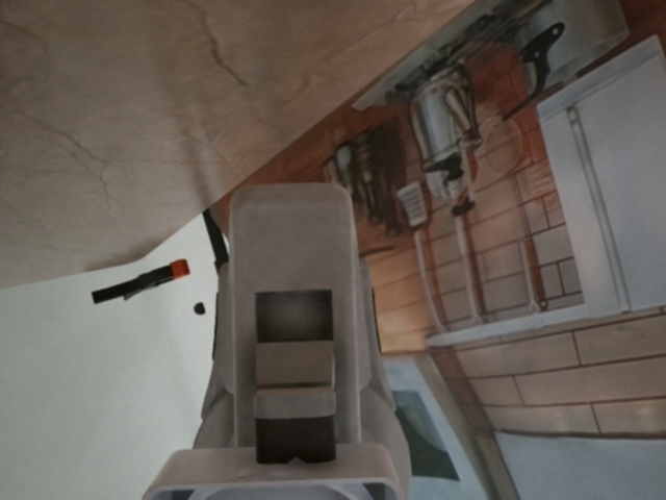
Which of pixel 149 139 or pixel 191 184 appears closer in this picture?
pixel 149 139

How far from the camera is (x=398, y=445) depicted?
25.6cm

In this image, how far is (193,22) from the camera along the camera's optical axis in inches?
11.96

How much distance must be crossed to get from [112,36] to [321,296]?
17.8 centimetres

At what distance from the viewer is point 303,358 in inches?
6.54

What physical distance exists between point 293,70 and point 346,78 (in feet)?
0.170

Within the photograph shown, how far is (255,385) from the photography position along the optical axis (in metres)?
0.183

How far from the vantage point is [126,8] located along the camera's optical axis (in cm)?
27.6

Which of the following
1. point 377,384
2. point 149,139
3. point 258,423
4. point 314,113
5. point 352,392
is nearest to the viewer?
point 258,423

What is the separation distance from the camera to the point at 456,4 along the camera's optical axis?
1.228 feet

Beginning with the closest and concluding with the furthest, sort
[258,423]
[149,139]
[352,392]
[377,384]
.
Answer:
1. [258,423]
2. [352,392]
3. [377,384]
4. [149,139]

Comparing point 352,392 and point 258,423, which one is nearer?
point 258,423

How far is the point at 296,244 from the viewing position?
0.621ft

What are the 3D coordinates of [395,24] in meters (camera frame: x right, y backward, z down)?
(0.037, -0.375, -0.131)

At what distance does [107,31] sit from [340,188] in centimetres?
15.6

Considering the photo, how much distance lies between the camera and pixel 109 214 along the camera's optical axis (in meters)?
0.574

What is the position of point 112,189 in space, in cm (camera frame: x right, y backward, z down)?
(-17.3, -50.8, -4.8)

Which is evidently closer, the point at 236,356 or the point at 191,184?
the point at 236,356

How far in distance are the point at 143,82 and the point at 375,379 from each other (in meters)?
0.205

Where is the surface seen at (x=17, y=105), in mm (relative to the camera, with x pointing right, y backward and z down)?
(-161, -329, -74)

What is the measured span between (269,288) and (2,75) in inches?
7.71

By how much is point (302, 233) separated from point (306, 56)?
8.64 inches

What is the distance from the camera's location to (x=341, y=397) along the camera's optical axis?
18.4 cm
